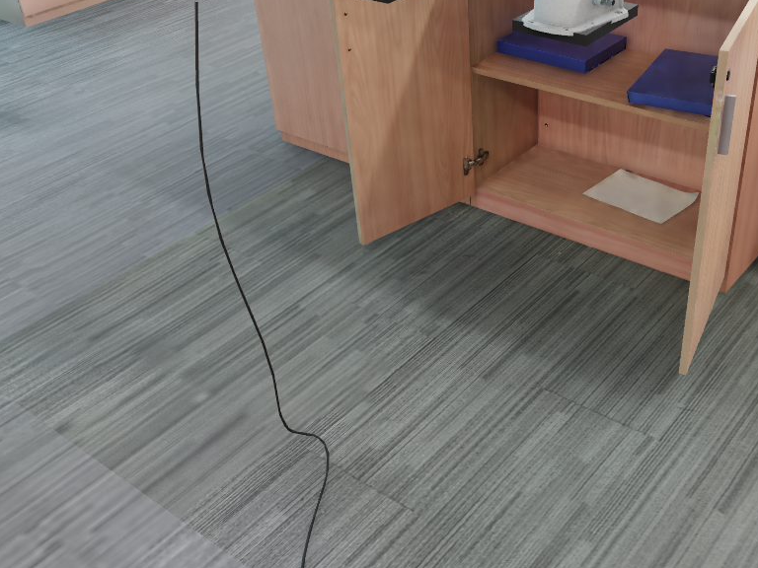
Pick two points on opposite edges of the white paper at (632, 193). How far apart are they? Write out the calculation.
Real size ≈ 30.2 cm
Edge pixels: (597, 183), (684, 209)
Size in the image = √((684 - 597)² + (209 - 183)²) = 91 px
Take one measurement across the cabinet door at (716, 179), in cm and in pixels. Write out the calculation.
Real size ≈ 84.4 cm
Edge pixels: (687, 371), (742, 10)
Size in the image = √((742 - 687)² + (371 - 10)²) = 365 px
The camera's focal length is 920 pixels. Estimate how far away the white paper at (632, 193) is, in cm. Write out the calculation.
Depth = focal length × real size / size in the image = 920 × 30.2 / 91 = 305.3 cm
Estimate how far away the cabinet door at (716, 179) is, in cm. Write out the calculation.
Depth = focal length × real size / size in the image = 920 × 84.4 / 365 = 212.7 cm
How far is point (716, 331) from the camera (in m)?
2.438
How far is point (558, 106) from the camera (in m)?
3.087
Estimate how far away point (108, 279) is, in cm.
277.5
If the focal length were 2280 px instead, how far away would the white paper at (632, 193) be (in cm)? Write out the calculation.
Depth = focal length × real size / size in the image = 2280 × 30.2 / 91 = 756.7 cm
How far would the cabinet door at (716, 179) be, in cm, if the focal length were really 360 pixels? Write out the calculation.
Depth = focal length × real size / size in the image = 360 × 84.4 / 365 = 83.2 cm
